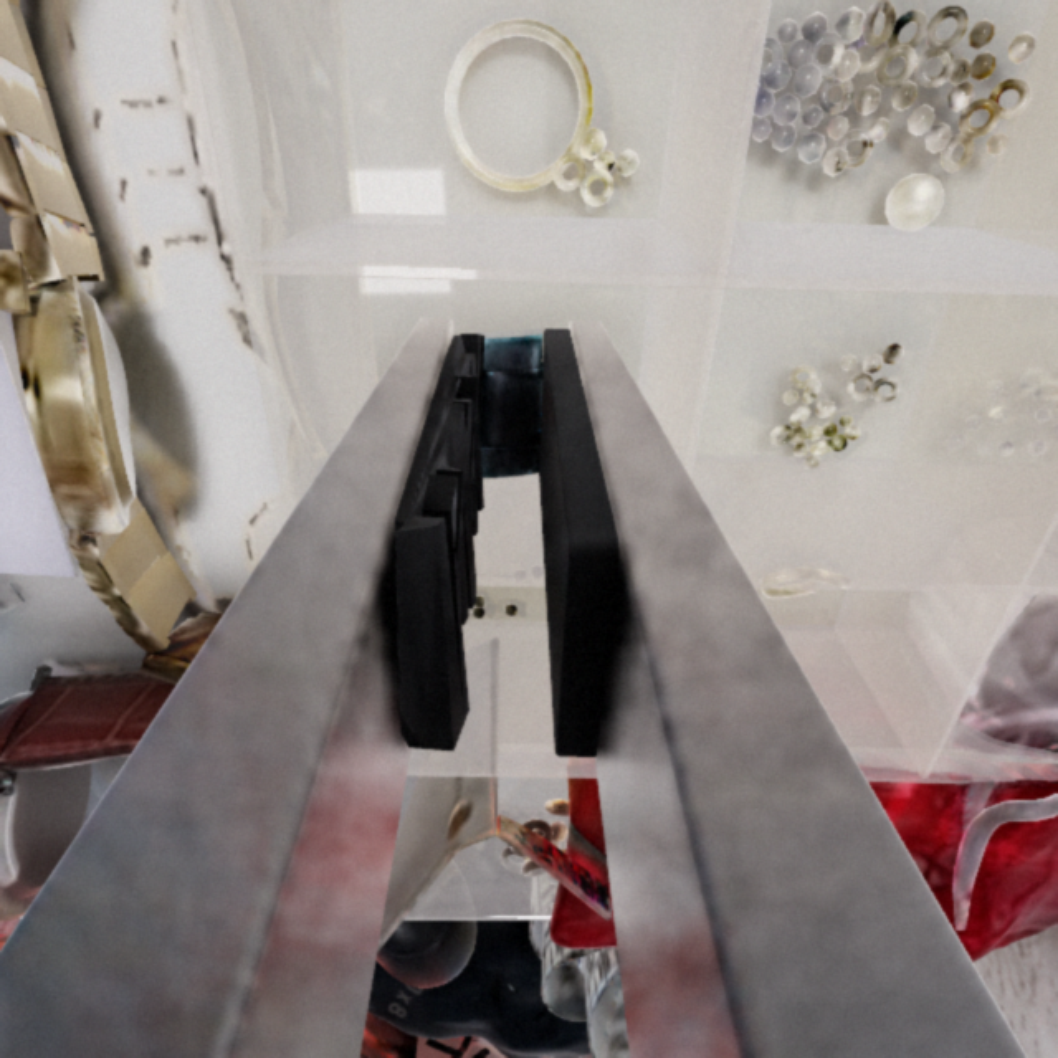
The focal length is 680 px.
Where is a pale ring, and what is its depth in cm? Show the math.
Location: (594, 142)
Edges: (462, 161), (593, 88)
Size in pixels = √((593 − 462)² + (161 − 88)²) = 150 px
True size ≈ 1.8 cm
Depth = focal length × true size / size in pixels = 680 × 1.8 / 150 = 8.2 cm
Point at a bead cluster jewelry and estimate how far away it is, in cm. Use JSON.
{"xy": [812, 78], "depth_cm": 8.1}
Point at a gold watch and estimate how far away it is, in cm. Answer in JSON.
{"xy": [83, 457], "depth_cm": 7.8}
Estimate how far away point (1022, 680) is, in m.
0.103
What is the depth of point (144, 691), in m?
0.131
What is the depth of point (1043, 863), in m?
0.115
